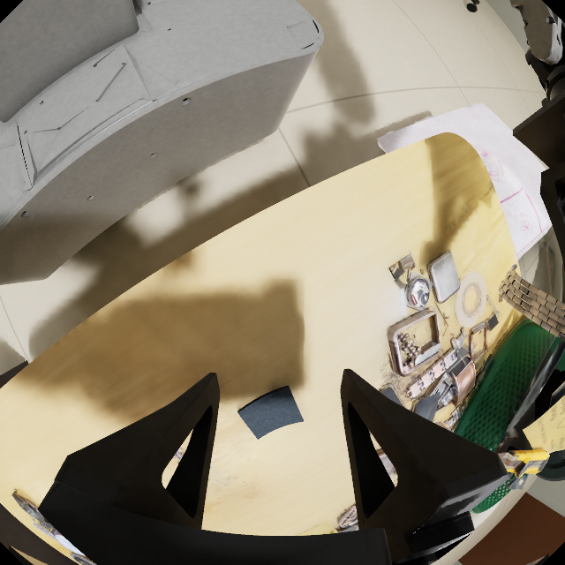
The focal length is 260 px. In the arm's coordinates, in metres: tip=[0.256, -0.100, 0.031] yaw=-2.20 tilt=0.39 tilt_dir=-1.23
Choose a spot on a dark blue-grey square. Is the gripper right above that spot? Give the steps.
Dark blue-grey square: at (262, 409)
Spot straight below the gripper: (263, 351)
Offset right in the image ≈ -0.001 m
Offset up in the image ≈ -0.039 m
Image right, in the arm's axes = (cos(yaw), sin(yaw)) = (cos(-2.20), sin(-2.20)) = (-0.589, -0.808)
Image up, in the arm's axes = (-sin(yaw), cos(yaw)) = (0.808, -0.589)
Move = offset right × image right + offset up × image up = -0.001 × (-0.589, -0.808) + (-0.039) × (0.808, -0.589) = (-0.031, 0.024) m
New position = tip + move = (0.256, -0.100) + (-0.031, 0.024) = (0.225, -0.076) m
Length of the move = √((-0.031)² + 0.024²) = 0.039 m
Lined up (within 0.02 m)? 0.039 ≥ 0.02, so no
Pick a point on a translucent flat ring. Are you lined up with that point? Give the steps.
Translucent flat ring: at (458, 295)
Spot straight below the gripper: (263, 351)
Offset right in the image ≈ 0.161 m
Offset up in the image ≈ 0.027 m
Image right, in the arm's axes = (cos(yaw), sin(yaw)) = (cos(-2.20), sin(-2.20)) = (-0.589, -0.808)
Image up, in the arm's axes = (-sin(yaw), cos(yaw)) = (0.808, -0.589)
Move = offset right × image right + offset up × image up = 0.161 × (-0.589, -0.808) + 0.027 × (0.808, -0.589) = (-0.073, -0.146) m
New position = tip + move = (0.256, -0.100) + (-0.073, -0.146) = (0.183, -0.246) m
Length of the move = √((-0.073)² + (-0.146)²) = 0.163 m
Lined up (within 0.02 m)? 0.163 ≥ 0.02, so no
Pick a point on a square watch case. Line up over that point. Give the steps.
Square watch case: at (418, 361)
Spot straight below the gripper: (263, 351)
Offset right in the image ≈ 0.114 m
Offset up in the image ≈ -0.019 m
Image right, in the arm's axes = (cos(yaw), sin(yaw)) = (cos(-2.20), sin(-2.20)) = (-0.589, -0.808)
Image up, in the arm's axes = (-sin(yaw), cos(yaw)) = (0.808, -0.589)
Move = offset right × image right + offset up × image up = 0.114 × (-0.589, -0.808) + (-0.019) × (0.808, -0.589) = (-0.082, -0.081) m
New position = tip + move = (0.256, -0.100) + (-0.082, -0.081) = (0.174, -0.181) m
Length of the move = √((-0.082)² + (-0.081)²) = 0.115 m
Lined up already (within 0.02 m)? 0.115 ≥ 0.02, so no
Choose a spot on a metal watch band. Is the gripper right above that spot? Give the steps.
Metal watch band: at (506, 287)
Spot straight below the gripper: (263, 351)
Offset right in the image ≈ 0.121 m
Offset up in the image ≈ 0.041 m
Image right, in the arm's axes = (cos(yaw), sin(yaw)) = (cos(-2.20), sin(-2.20)) = (-0.589, -0.808)
Image up, in the arm's axes = (-sin(yaw), cos(yaw)) = (0.808, -0.589)
Move = offset right × image right + offset up × image up = 0.121 × (-0.589, -0.808) + 0.041 × (0.808, -0.589) = (-0.038, -0.122) m
New position = tip + move = (0.256, -0.100) + (-0.038, -0.122) = (0.218, -0.222) m
Length of the move = √((-0.038)² + (-0.122)²) = 0.128 m
Lined up (within 0.02 m)? 0.128 ≥ 0.02, so no
